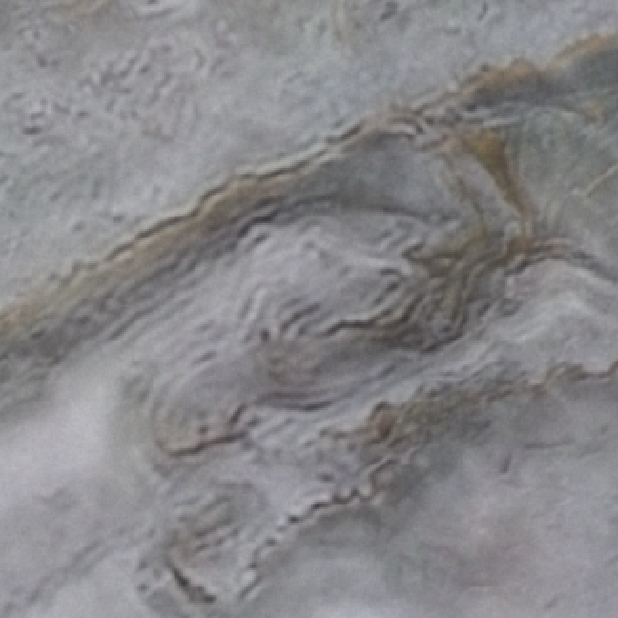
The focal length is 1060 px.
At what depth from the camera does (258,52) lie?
7.16 inches

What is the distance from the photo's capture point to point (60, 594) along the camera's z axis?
18.6 centimetres

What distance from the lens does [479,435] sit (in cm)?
19.1

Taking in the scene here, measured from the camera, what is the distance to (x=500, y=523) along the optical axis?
193mm

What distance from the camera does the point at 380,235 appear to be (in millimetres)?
187

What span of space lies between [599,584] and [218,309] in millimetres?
85

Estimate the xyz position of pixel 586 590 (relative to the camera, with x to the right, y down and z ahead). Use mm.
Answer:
(49, 51, 196)

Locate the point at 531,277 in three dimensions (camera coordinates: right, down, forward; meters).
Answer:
(0.038, -0.005, 0.190)

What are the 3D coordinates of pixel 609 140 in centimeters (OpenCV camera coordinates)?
(5.1, -2.9, 18.9)

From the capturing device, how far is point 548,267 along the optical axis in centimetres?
19.0

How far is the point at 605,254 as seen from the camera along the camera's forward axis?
19.1 centimetres

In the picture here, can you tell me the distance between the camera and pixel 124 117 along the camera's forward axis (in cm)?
18.1

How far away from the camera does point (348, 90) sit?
7.25 inches

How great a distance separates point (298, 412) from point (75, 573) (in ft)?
0.163
